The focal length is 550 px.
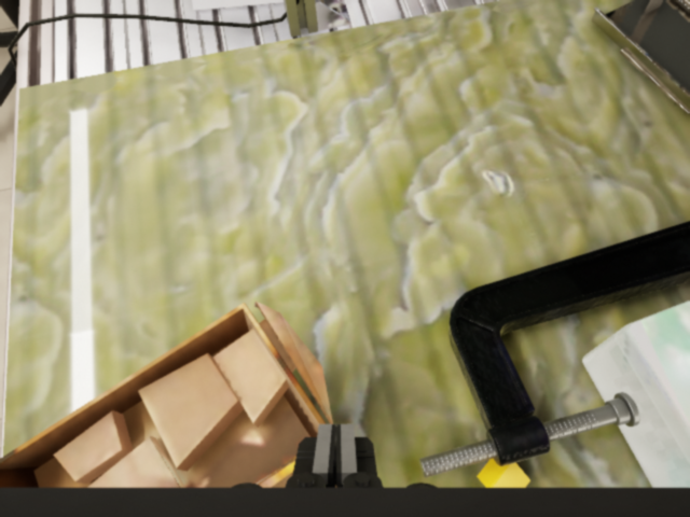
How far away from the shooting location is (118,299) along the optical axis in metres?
0.466

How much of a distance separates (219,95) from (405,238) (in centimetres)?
24.6

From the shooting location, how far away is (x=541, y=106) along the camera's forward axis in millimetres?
530

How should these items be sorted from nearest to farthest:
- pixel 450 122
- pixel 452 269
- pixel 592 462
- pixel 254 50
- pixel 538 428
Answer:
pixel 538 428
pixel 592 462
pixel 452 269
pixel 450 122
pixel 254 50

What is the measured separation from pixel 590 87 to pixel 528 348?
277 mm

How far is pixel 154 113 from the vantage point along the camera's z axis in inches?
21.64

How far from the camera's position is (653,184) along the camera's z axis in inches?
19.21

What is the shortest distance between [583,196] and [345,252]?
0.217m

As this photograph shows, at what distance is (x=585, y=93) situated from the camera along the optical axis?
53.4 cm

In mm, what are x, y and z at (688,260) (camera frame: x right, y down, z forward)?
(271, 1, 433)

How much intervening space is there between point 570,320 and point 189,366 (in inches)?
11.75

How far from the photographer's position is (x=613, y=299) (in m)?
0.430

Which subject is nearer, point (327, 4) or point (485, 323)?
point (485, 323)

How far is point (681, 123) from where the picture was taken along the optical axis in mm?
514

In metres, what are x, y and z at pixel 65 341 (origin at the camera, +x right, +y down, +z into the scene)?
(-0.231, 0.069, 0.453)

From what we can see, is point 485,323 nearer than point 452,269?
Yes

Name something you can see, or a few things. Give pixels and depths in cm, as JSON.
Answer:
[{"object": "light brown block", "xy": [195, 391], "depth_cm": 30.7}]

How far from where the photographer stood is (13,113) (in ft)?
5.044
